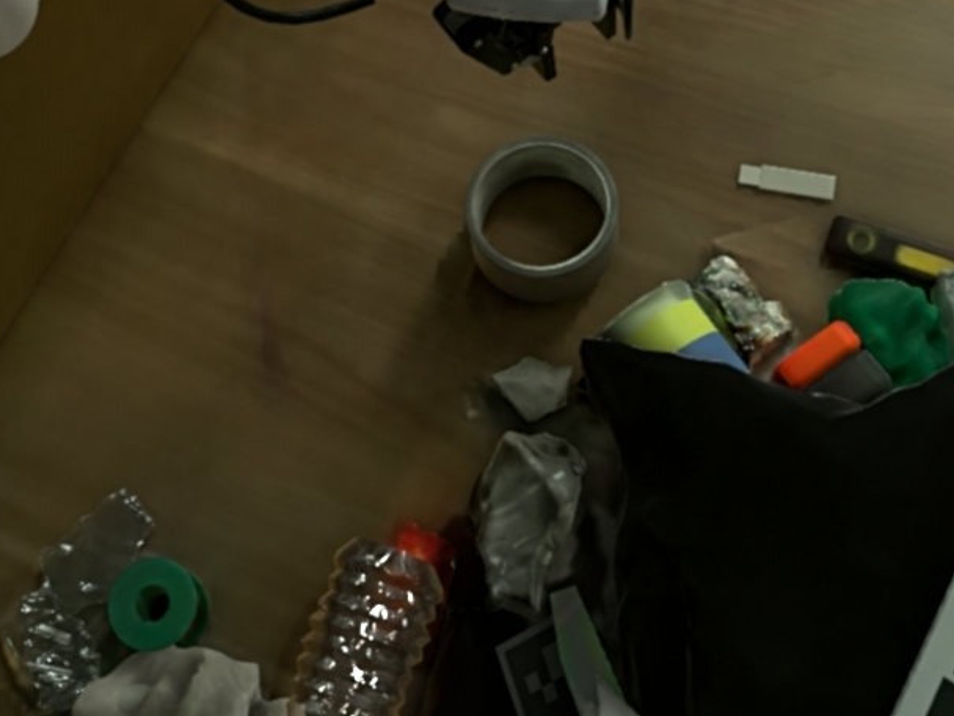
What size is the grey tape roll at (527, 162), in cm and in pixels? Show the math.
Actual size ≈ 9.7 cm
Edges: (541, 136), (541, 302)
Size in the image = 302 − 136 = 166 px
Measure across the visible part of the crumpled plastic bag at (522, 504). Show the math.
Actual size ≈ 10.1 cm
Edges: (496, 610), (540, 433)
Size in the image = √((540 − 496)² + (610 − 433)²) = 182 px
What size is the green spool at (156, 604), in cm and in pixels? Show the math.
Actual size ≈ 5.6 cm
Edges: (108, 604), (208, 604)
Size in the image = 208 − 108 = 100 px
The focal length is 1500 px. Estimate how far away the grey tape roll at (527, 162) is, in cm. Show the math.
Distance = focal length × actual size / size in the image = 1500 × 9.7 / 166 = 87.7 cm
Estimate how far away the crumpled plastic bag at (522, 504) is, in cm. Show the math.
Distance = focal length × actual size / size in the image = 1500 × 10.1 / 182 = 83.2 cm
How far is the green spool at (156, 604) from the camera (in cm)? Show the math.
Distance = focal length × actual size / size in the image = 1500 × 5.6 / 100 = 84.0 cm
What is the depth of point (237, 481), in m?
0.862
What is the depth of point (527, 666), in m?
0.776
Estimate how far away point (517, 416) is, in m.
0.859
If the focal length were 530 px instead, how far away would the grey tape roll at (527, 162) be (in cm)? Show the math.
Distance = focal length × actual size / size in the image = 530 × 9.7 / 166 = 31.0 cm
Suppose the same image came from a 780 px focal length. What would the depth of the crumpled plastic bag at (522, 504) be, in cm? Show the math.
Distance = focal length × actual size / size in the image = 780 × 10.1 / 182 = 43.3 cm
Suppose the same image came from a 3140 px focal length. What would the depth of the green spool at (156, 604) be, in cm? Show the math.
Distance = focal length × actual size / size in the image = 3140 × 5.6 / 100 = 175.8 cm
